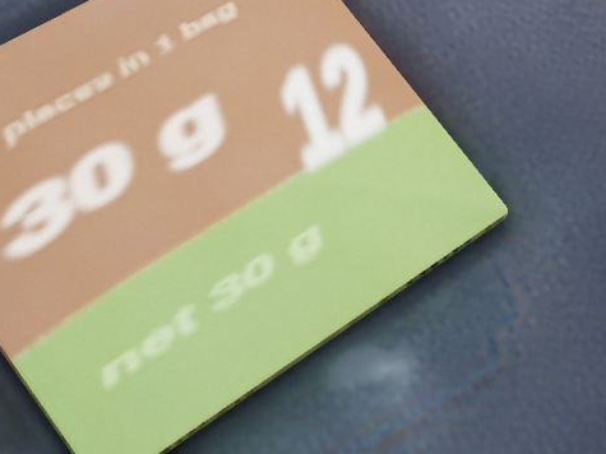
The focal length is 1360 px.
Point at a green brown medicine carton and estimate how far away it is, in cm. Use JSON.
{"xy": [96, 223], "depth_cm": 21.5}
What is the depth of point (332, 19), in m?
0.241
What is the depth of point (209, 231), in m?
0.218
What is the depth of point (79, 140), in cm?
22.1
